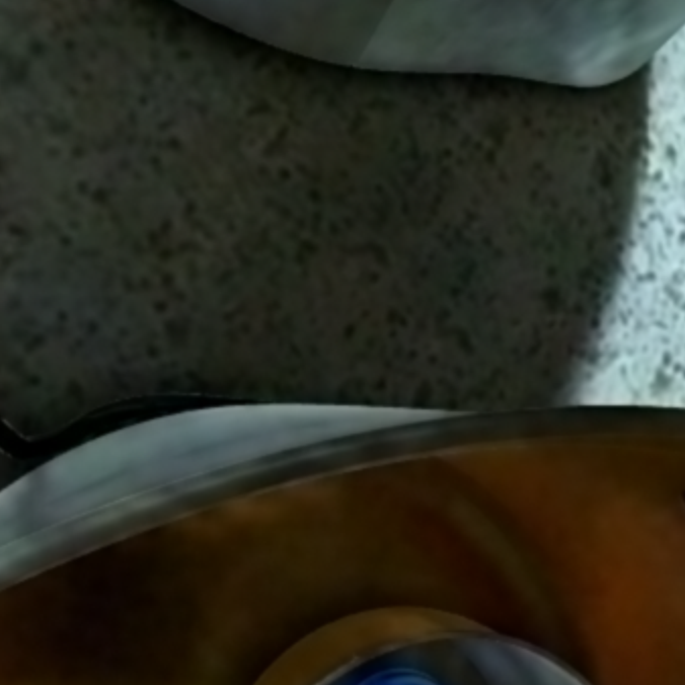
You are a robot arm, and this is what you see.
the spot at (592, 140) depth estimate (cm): 22.5
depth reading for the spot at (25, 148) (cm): 16.4
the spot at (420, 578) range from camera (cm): 18.6
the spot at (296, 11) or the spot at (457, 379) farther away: spot at (457, 379)
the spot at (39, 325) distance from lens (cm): 16.0
